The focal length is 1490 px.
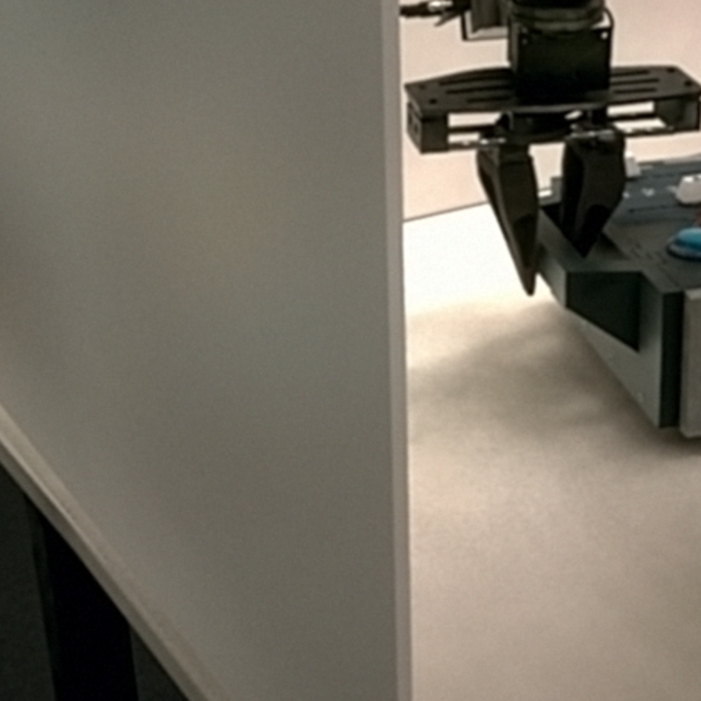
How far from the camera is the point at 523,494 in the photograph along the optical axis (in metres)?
0.716

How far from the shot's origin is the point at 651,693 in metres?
0.569

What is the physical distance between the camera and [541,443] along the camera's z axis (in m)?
0.763

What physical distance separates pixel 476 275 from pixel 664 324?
27.7cm

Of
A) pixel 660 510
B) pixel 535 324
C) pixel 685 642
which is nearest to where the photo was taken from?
pixel 685 642

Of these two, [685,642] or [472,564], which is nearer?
[685,642]

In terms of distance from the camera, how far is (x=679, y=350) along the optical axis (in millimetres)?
729

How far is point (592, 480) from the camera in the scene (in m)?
0.725

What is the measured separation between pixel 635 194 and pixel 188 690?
40.9 cm

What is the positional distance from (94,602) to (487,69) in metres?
0.493

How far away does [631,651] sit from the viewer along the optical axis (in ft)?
1.951

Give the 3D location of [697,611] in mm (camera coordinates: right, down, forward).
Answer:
(145, 109, 618)

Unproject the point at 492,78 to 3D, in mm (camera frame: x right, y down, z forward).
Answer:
(74, -142, 771)

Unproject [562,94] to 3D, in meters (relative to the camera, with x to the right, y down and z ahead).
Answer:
(0.107, -0.129, 0.747)

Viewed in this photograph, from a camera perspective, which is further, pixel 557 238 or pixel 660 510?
pixel 557 238

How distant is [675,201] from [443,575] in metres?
0.297

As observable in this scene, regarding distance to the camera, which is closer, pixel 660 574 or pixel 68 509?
pixel 660 574

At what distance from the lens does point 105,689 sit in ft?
3.552

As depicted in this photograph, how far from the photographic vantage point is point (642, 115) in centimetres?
78.6

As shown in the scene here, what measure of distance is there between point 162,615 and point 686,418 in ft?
0.908

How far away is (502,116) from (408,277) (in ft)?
0.811

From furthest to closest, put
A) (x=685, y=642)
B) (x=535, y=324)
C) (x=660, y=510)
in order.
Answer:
(x=535, y=324) → (x=660, y=510) → (x=685, y=642)

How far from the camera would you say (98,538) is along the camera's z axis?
69.9cm
